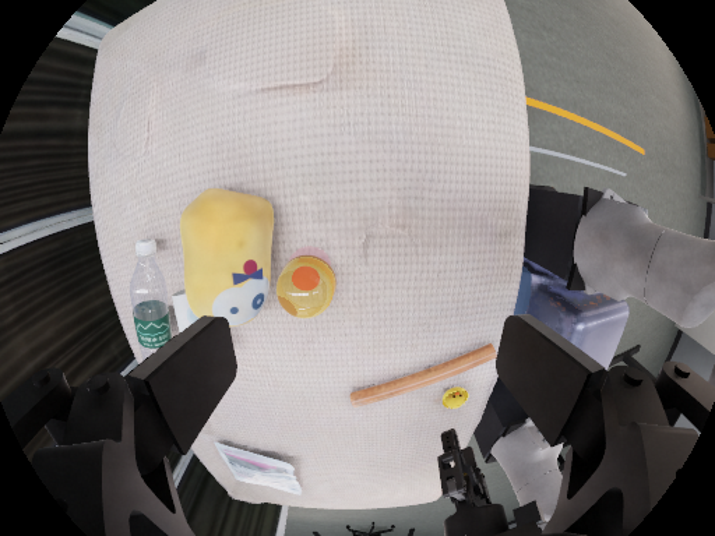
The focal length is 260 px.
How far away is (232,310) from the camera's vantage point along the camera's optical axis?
258mm

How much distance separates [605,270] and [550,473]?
0.427 m

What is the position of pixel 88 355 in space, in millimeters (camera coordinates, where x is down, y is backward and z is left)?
(242, -423, 745)

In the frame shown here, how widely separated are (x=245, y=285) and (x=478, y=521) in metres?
0.363

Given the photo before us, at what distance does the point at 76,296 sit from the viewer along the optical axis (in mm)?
430

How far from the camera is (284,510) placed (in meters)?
0.646

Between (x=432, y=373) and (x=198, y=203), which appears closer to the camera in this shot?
(x=198, y=203)

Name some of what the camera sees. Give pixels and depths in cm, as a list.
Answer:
- translucent yellow dome toy (307, 285): 27.7 cm
- brown wooden stick (384, 392): 36.6 cm
- yellow plush toy (245, 221): 25.6 cm
- clear plastic water bottle (143, 284): 27.6 cm

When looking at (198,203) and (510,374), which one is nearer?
(510,374)

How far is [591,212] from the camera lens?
0.939 ft

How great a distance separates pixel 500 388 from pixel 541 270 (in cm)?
32.7

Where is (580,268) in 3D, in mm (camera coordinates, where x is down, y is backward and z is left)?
(1, -316, -358)

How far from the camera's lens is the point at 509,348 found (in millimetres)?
68

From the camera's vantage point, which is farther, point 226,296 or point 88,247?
point 88,247

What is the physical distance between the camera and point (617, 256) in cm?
23.2

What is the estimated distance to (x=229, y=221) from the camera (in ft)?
0.810

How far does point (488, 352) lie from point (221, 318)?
1.259ft

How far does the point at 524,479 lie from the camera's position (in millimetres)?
343
